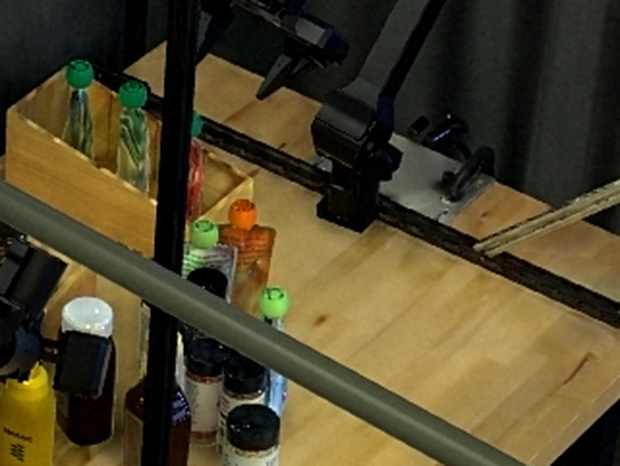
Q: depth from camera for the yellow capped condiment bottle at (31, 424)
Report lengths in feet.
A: approximately 11.3 ft
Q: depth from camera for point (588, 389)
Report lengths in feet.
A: approximately 12.1 ft
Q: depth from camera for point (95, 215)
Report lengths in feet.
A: approximately 12.6 ft
